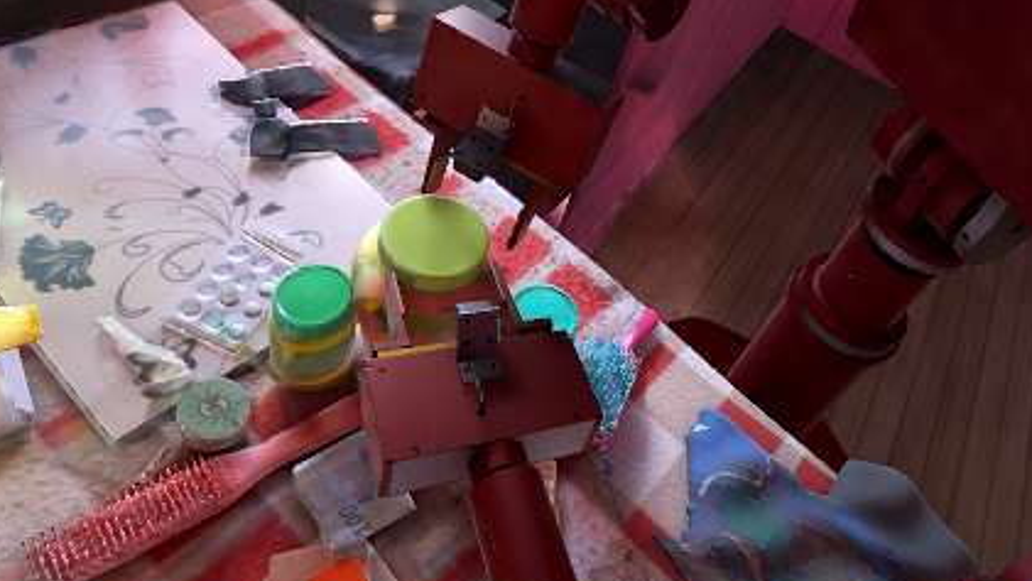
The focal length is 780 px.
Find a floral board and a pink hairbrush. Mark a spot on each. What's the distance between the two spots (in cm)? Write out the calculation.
Floral board: pixel (133, 202), depth ≈ 68.9 cm
Pink hairbrush: pixel (160, 518), depth ≈ 52.1 cm
Difference across the image ≈ 24.1 cm
Depth difference = 68.9 - 52.1 = 16.8 cm
Straight-line distance = sqrt(difference across the image^2 + depth difference^2) = sqrt(24.1^2 + 16.8^2) = 29.4 cm
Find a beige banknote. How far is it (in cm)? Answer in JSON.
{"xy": [292, 567], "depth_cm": 53.1}
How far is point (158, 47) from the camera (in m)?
0.826
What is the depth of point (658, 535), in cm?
62.0
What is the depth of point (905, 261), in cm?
78.5
